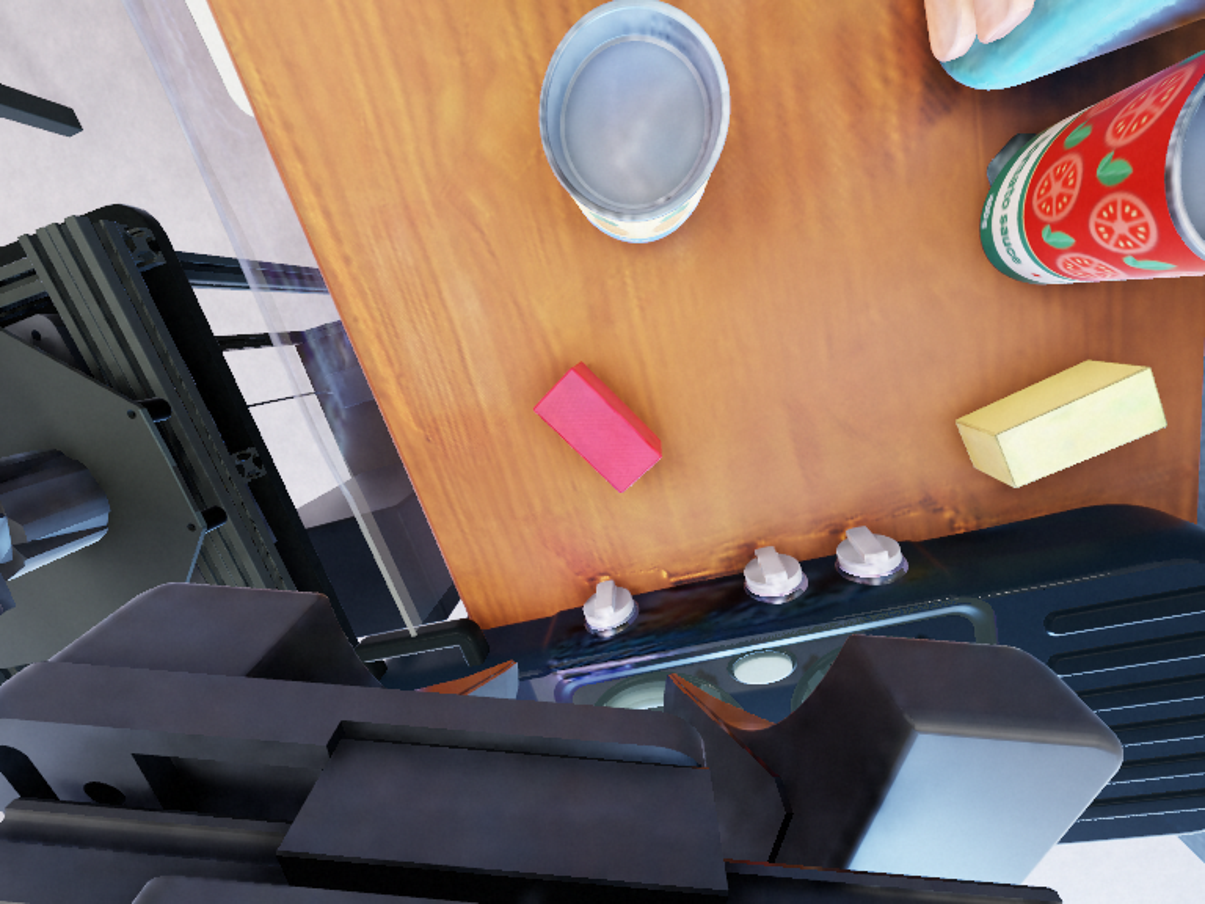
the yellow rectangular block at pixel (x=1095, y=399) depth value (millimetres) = 195
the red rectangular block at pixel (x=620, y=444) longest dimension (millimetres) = 61
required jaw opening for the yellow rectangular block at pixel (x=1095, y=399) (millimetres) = 41
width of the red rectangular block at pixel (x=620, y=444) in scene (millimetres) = 34
